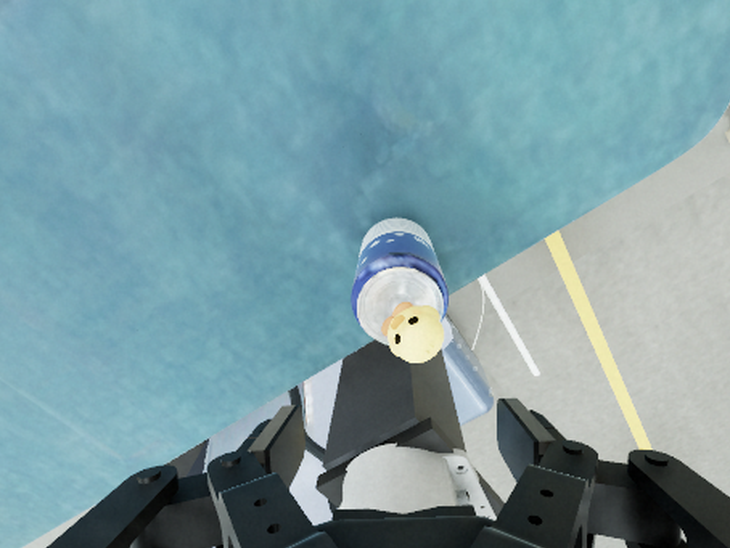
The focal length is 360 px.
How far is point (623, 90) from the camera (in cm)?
28.0
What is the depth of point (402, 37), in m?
0.264
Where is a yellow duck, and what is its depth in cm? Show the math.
Pixel: (407, 323)
Edges: (393, 353), (436, 310)
Size in the image = sqrt((436 - 393)^2 + (353 - 310)^2) = 61 px
Actual size ≈ 3.7 cm
Depth = focal length * actual size / size in the image = 360 * 3.7 / 61 = 21.8 cm
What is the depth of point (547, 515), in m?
0.067
